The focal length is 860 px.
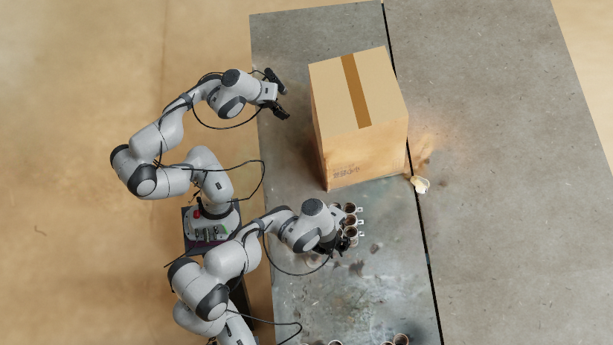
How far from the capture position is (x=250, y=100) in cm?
301.4

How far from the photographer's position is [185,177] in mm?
3061

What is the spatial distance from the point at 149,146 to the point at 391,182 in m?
1.097

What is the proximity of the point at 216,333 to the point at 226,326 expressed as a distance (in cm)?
7.8

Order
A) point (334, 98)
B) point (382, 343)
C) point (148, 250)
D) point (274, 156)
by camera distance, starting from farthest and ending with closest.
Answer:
point (148, 250) → point (274, 156) → point (334, 98) → point (382, 343)

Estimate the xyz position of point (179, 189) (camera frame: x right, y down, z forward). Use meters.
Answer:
(-0.451, 0.061, 3.056)

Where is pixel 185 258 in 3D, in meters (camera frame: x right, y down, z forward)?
(-0.363, 0.257, 2.582)

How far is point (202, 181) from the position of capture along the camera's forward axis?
3118 mm

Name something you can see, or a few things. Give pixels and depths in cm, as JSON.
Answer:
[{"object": "brown box", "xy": [360, 123], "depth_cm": 323.0}]

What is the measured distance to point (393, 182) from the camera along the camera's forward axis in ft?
11.562

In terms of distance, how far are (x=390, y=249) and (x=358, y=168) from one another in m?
0.344

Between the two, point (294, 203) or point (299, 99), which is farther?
point (299, 99)

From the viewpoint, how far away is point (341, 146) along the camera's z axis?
3.275 meters

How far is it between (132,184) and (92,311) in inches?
64.88

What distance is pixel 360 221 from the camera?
135.27 inches

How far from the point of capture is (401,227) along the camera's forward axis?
3.411 metres

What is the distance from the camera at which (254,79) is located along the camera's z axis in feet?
9.851

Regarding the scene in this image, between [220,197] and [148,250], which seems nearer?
[220,197]
